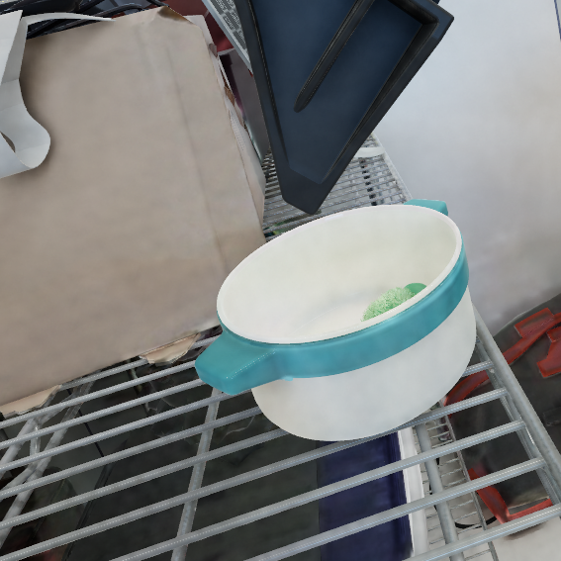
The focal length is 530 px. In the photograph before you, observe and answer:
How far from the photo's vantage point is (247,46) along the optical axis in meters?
0.151

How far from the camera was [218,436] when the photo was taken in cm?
75.8

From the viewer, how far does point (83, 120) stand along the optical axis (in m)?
0.376

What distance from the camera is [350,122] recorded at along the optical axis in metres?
0.166

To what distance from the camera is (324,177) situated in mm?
176

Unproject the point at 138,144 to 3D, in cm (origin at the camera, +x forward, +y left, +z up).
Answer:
(37.4, 9.2, 9.4)

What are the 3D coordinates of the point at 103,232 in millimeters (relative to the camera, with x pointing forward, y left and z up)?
(382, 110, 37)

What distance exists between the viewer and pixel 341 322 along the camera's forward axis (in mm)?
337

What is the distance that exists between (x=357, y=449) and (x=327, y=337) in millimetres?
596

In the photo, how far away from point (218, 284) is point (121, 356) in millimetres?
72

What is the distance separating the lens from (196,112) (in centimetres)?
36.9

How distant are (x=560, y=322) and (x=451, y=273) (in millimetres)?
944

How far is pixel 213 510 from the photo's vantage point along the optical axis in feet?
2.505

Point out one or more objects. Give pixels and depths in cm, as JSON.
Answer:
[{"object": "white bowl", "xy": [320, 361], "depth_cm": 23.0}, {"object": "white strap", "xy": [0, 104], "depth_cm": 37.1}]
